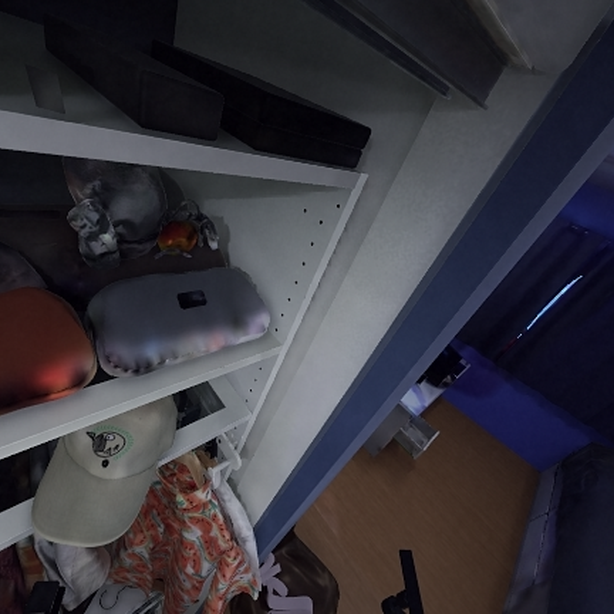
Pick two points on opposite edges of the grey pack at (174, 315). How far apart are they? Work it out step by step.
Real span ≈ 12.2 cm
Endpoints: (161, 273), (188, 359)
Span in the image = √((188 - 161)² + (359 - 273)²) = 90 px
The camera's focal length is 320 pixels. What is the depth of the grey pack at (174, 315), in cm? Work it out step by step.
Depth = focal length × real span / span in the image = 320 × 12.2 / 90 = 43.4 cm
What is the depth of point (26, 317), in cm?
32.4
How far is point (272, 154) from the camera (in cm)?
28.0
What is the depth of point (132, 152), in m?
0.20
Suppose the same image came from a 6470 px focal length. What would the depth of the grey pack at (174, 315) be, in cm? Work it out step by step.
Depth = focal length × real span / span in the image = 6470 × 12.2 / 90 = 877.0 cm
